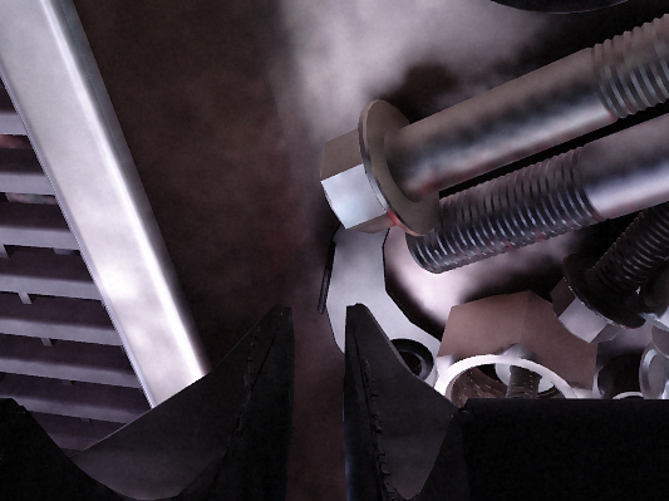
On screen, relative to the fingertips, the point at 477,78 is higher.
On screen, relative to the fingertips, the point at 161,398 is lower.
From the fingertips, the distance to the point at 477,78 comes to 0.040 m.
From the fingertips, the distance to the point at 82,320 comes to 0.076 m.
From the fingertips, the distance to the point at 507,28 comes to 0.048 m.
